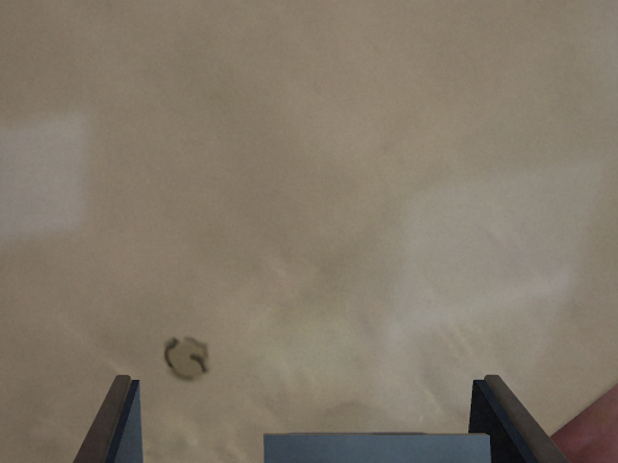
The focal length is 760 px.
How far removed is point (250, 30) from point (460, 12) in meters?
0.072

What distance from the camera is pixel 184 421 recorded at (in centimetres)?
30.0

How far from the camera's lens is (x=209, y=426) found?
0.302 meters

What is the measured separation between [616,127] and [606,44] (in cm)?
3.0

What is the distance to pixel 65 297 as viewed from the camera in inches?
11.16

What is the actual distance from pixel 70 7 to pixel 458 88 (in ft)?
0.454

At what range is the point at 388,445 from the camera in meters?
0.091

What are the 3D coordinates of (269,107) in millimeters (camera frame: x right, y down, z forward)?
(-14, -44, 270)

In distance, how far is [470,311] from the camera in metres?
0.298

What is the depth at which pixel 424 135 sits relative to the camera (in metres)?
0.276

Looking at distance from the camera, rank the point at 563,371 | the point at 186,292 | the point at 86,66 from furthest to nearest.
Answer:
the point at 563,371
the point at 186,292
the point at 86,66

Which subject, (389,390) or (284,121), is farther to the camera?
(389,390)

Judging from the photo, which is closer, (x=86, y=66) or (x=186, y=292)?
(x=86, y=66)

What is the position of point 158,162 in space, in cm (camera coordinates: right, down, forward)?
(-5.4, -2.5, 27.3)

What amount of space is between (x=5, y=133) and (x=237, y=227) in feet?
0.298

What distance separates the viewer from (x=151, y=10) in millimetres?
261

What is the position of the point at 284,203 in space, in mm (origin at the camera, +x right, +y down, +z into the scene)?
(-9, -10, 279)

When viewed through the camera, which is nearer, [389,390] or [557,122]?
[557,122]

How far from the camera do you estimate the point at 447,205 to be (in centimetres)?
28.4

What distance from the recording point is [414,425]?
311mm

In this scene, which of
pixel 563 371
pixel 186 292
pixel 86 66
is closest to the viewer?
pixel 86 66

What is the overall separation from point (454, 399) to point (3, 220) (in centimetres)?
19.0

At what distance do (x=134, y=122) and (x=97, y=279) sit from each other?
0.201 ft
